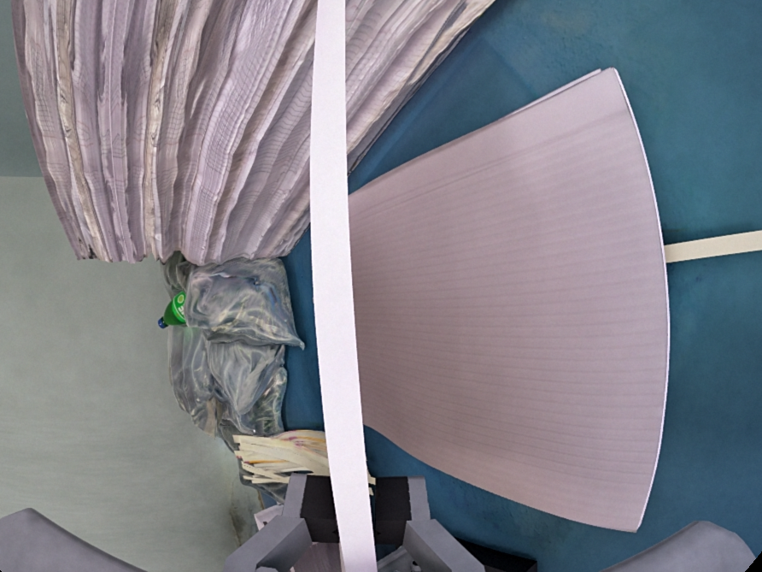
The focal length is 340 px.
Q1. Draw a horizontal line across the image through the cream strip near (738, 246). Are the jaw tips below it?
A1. yes

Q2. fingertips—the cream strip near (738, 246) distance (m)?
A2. 0.213 metres

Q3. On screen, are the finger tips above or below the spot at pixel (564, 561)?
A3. above

